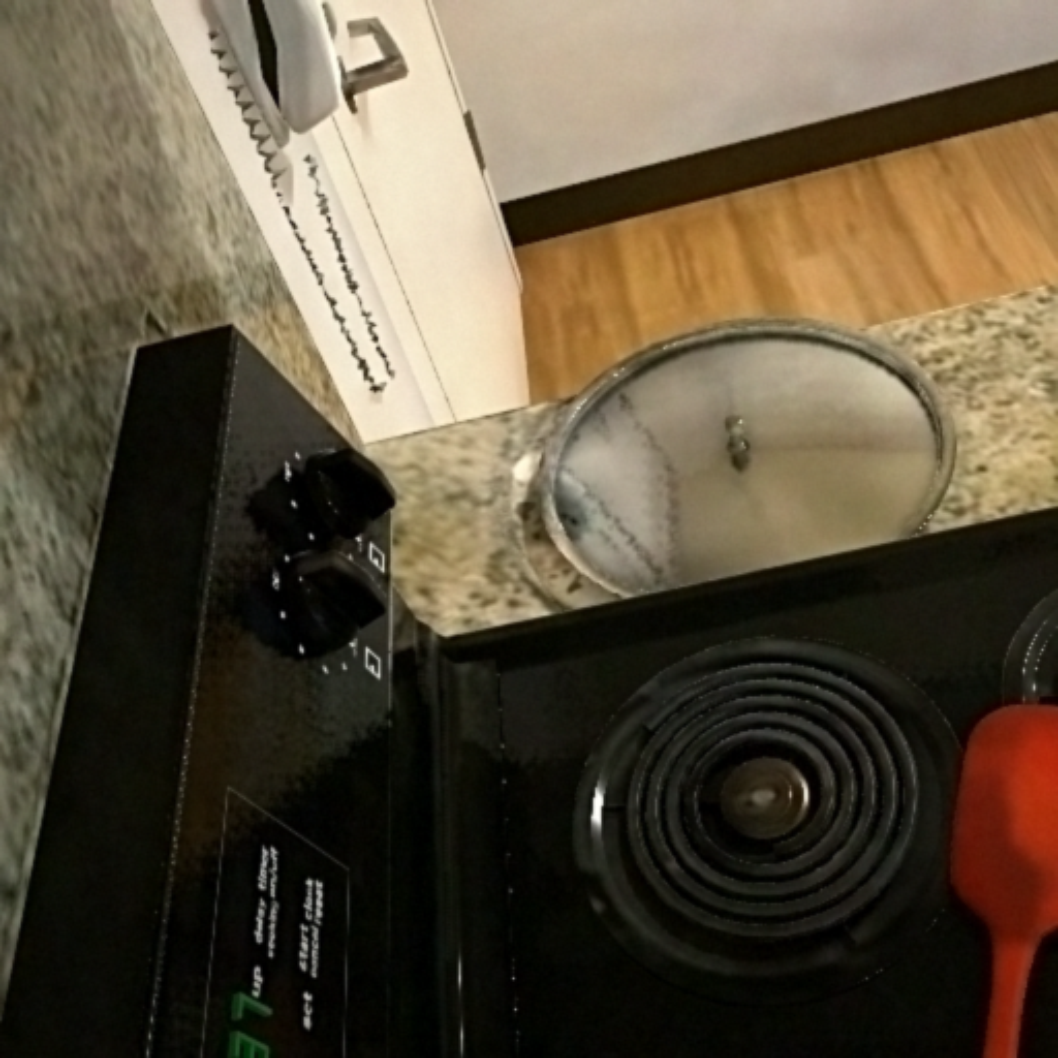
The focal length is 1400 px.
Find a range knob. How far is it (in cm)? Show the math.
Pixel: (339, 614)
Opposite edges: (295, 553), (360, 629)
Apparent span = sqrt((360 - 295)**2 + (629 - 553)**2) = 100 px
Actual span ~ 4.9 cm
Depth = focal length * actual span / apparent span = 1400 * 4.9 / 100 = 68.6 cm
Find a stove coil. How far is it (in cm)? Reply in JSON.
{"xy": [780, 930], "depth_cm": 71.3}
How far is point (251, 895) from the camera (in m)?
0.53
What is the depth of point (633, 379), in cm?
110.0
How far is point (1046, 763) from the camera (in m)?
0.73
